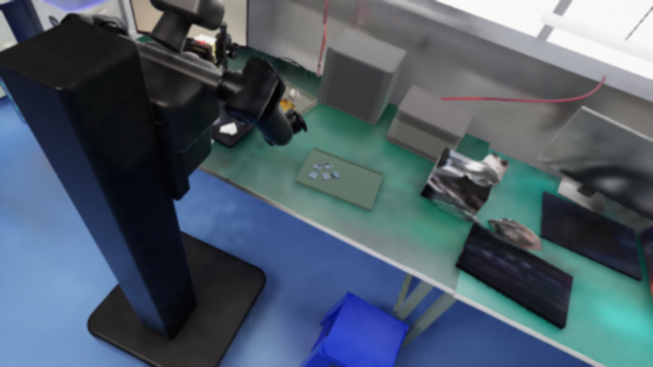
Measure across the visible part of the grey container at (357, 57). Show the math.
Physical size ≈ 31.1 cm
Edges: (332, 40), (399, 67)
Apparent size = √((399 - 332)² + (67 - 40)²) = 72 px
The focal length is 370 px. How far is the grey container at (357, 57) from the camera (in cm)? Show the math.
Depth = focal length × physical size / apparent size = 370 × 31.1 / 72 = 159.8 cm
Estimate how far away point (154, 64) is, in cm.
89.7
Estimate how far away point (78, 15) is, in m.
0.884
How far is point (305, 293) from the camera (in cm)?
199.3
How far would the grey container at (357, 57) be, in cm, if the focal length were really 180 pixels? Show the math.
Depth = focal length × physical size / apparent size = 180 × 31.1 / 72 = 77.8 cm
